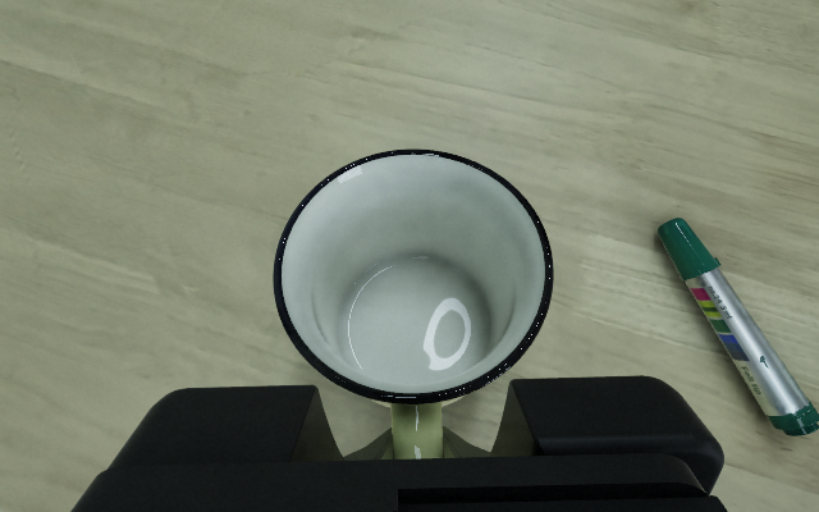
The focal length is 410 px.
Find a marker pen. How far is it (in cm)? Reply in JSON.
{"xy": [756, 371], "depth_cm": 20.3}
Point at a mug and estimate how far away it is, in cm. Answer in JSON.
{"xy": [384, 246], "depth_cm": 21.2}
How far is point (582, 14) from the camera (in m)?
0.288
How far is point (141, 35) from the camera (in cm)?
28.0
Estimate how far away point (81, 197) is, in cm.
24.5
